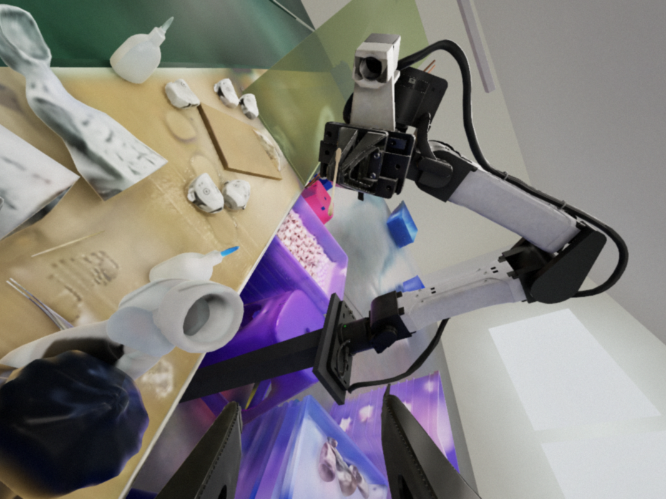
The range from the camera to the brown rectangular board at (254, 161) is 60.2 cm.
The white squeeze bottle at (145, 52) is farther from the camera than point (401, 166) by 5.7 cm.
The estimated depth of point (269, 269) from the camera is 119.5 cm.
